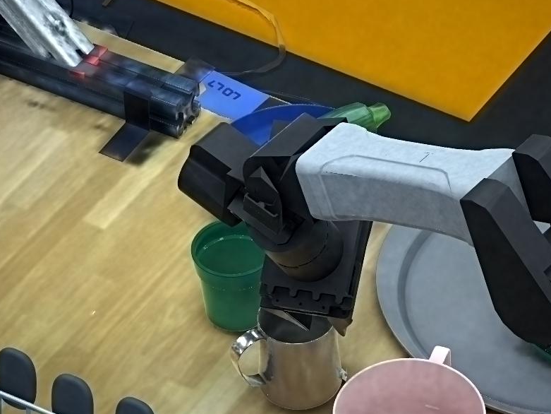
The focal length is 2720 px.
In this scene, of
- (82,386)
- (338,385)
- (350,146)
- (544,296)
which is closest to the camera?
(544,296)

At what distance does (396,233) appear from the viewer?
252.4 centimetres

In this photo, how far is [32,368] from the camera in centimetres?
224.8

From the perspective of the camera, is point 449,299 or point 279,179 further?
point 449,299

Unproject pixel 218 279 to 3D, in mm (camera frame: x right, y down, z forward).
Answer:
(-50, 64, 2394)

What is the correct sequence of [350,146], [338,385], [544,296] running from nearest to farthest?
1. [544,296]
2. [350,146]
3. [338,385]

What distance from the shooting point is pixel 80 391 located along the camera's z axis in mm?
2224

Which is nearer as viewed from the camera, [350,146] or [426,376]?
[350,146]

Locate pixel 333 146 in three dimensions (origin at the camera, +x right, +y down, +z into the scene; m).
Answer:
(0.044, -0.046, 2.073)

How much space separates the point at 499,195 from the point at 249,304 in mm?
531

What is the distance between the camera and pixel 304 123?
212.8 cm

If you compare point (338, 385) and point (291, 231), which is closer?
point (291, 231)

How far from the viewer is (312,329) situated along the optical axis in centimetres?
240.6

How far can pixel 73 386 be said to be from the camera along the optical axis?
2.225m

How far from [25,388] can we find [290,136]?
33.3 cm

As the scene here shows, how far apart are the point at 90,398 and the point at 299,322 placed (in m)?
0.203

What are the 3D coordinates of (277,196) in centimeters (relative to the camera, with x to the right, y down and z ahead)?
(0.2, -0.8, 209.7)

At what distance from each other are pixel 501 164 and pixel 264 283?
1.153 feet

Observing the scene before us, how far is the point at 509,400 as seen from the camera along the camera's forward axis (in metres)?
2.375

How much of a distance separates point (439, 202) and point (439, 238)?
54.2 cm

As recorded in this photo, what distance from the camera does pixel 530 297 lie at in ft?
6.389

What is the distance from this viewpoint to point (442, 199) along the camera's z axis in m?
1.983

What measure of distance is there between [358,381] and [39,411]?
271 mm
